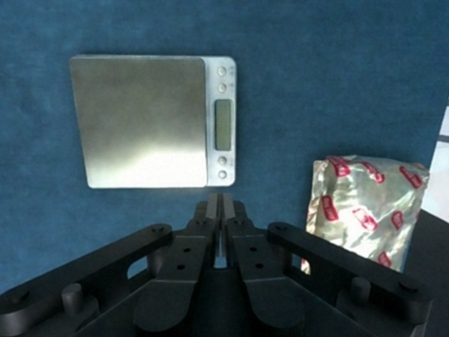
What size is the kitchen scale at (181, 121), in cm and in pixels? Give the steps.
True size ≈ 12.0 cm
Opposite edges: (77, 121), (236, 121)
Size in the image = 236 − 77 = 159 px
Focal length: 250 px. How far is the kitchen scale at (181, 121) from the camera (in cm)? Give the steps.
Depth = focal length × true size ÷ size in the image = 250 × 12.0 ÷ 159 = 18.9 cm
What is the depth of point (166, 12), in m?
0.190
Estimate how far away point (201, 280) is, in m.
0.077
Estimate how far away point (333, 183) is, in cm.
20.3
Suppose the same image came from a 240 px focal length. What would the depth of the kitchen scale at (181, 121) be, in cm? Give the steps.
Depth = focal length × true size ÷ size in the image = 240 × 12.0 ÷ 159 = 18.1 cm
